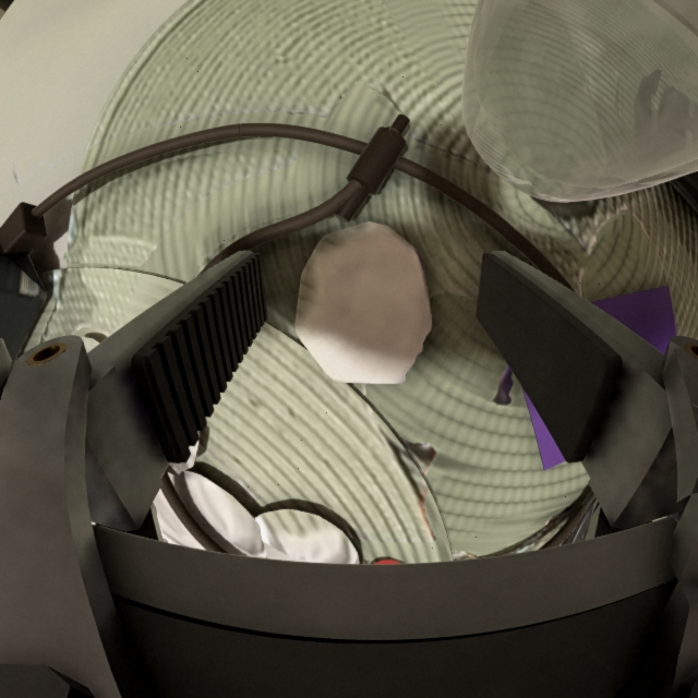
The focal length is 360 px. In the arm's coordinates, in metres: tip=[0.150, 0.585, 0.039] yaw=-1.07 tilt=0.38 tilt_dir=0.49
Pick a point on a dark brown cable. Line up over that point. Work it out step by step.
Dark brown cable: at (365, 181)
Going straight down, the gripper lands at: (371, 280)
Error right in the picture ≈ -0.001 m
Error up in the picture ≈ 0.033 m
Picture right, in the arm's axes = (cos(yaw), sin(yaw)) = (cos(-1.07), sin(-1.07)) = (0.480, -0.877)
Picture up, in the arm's axes = (-sin(yaw), cos(yaw)) = (0.877, 0.480)
Move = error right × picture right + error up × picture up = -0.001 × (0.480, -0.877) + 0.033 × (0.877, 0.480) = (0.028, 0.017) m
New position = tip + move = (0.150, 0.585) + (0.028, 0.017) = (0.178, 0.602) m
Length of the move = √(0.028² + 0.017²) = 0.033 m
Lined up before the move (within 0.02 m)? 0.033 ≥ 0.02, so no
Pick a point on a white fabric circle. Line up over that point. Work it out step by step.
White fabric circle: at (337, 317)
Going straight down, the gripper lands at: (371, 280)
Error right in the picture ≈ -0.012 m
Error up in the picture ≈ -0.013 m
Picture right, in the arm's axes = (cos(yaw), sin(yaw)) = (cos(-1.07), sin(-1.07)) = (0.480, -0.877)
Picture up, in the arm's axes = (-sin(yaw), cos(yaw)) = (0.877, 0.480)
Move = error right × picture right + error up × picture up = -0.012 × (0.480, -0.877) + (-0.013) × (0.877, 0.480) = (-0.017, 0.004) m
New position = tip + move = (0.150, 0.585) + (-0.017, 0.004) = (0.133, 0.589) m
Length of the move = √((-0.017)² + 0.004²) = 0.017 m
Lined up before the move (within 0.02 m)? 0.017 < 0.02, so yes
